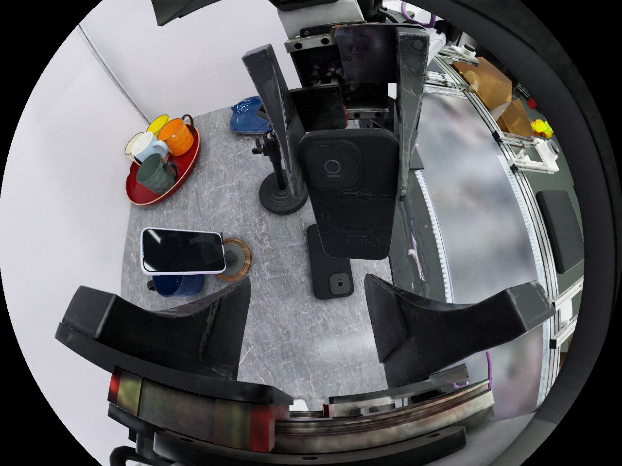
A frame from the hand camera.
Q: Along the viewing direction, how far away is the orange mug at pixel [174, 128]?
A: 0.514 meters
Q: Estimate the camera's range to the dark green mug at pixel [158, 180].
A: 0.441 meters
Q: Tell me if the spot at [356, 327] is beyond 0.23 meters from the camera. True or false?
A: True
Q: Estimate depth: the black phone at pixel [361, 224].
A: 0.198 meters
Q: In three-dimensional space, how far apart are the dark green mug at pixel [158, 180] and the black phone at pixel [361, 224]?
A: 0.515 meters
